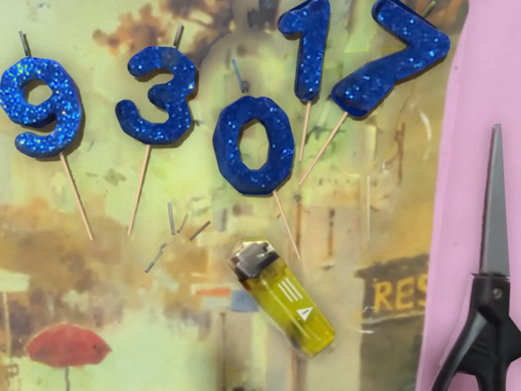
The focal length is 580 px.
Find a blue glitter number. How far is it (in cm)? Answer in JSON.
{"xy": [314, 20], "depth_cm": 30.7}
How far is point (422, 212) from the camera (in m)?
0.34
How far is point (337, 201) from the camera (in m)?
0.34
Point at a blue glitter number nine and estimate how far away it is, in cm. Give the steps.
Position in the image: (31, 115)
Opposite edges: (24, 58), (92, 240)
Size in the image = sqrt((92 - 24)**2 + (240 - 58)**2) = 194 px
Actual size ~ 10.7 cm
Distance from the camera = focal length * actual size / size in the image = 580 * 10.7 / 194 = 32.0 cm
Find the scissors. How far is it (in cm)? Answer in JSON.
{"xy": [479, 328], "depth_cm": 34.6}
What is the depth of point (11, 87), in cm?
31.4
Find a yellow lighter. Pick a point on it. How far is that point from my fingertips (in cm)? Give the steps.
Where the fingertips would meet: at (208, 305), depth ~ 9.3 cm
Yellow lighter: at (293, 323), depth ~ 34.4 cm
Ahead = object depth - fingertip depth = 34.4 - 9.3 = 25.1 cm
Right of the fingertips ~ 5.8 cm
Down from the fingertips ~ 5.8 cm
Distance = sqrt(ahead**2 + right**2 + down**2) = sqrt(25.1**2 + 5.8**2 + 5.8**2) = 26.4 cm
